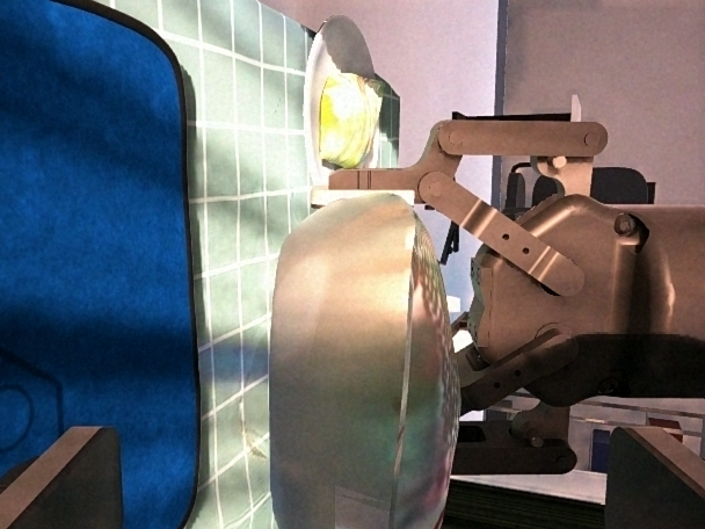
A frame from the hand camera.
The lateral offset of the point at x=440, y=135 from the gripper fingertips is 32 mm to the right.
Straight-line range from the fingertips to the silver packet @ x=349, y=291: 32 mm.
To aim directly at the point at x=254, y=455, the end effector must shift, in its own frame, down.
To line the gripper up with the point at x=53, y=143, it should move 131 mm to the left and 67 mm up.
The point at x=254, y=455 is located 393 mm from the end effector's fingertips.
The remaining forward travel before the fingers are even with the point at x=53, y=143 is 184 mm.
